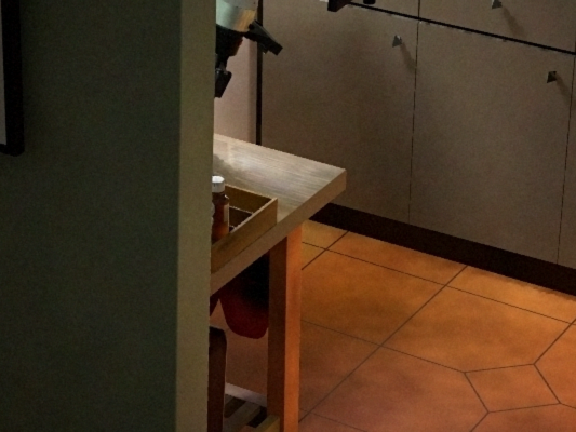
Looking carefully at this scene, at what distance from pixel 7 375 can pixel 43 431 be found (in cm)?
12.5

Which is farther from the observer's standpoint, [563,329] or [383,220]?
[383,220]

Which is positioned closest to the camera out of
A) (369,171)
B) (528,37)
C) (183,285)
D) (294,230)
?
(183,285)

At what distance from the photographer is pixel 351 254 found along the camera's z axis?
5842 millimetres

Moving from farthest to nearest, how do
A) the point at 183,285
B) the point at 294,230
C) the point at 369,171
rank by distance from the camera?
the point at 369,171 > the point at 294,230 > the point at 183,285

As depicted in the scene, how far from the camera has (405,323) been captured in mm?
5526

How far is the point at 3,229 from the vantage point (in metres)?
3.870

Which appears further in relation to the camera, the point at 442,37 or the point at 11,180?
the point at 442,37

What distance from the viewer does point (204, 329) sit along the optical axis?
384.7 cm

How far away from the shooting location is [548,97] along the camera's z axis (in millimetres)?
5421

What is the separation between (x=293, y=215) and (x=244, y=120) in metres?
1.839

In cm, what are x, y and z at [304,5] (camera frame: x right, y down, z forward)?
(4.2, -55.0, 567.8)

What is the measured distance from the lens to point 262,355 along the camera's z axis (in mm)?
5369

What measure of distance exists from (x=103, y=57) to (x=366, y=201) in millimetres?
2300

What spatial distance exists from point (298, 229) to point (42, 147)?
0.721 metres

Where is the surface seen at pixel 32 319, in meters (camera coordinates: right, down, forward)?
(-0.461, 0.187, 3.921)

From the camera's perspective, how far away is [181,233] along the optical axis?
367.4cm

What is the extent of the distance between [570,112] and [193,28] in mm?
2069

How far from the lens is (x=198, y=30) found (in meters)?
3.543

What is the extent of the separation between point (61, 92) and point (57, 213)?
0.234 metres

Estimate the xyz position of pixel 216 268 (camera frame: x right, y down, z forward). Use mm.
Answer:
(-128, 94, 3878)

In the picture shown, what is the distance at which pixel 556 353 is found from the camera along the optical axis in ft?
17.766

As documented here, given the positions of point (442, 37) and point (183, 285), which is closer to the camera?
point (183, 285)
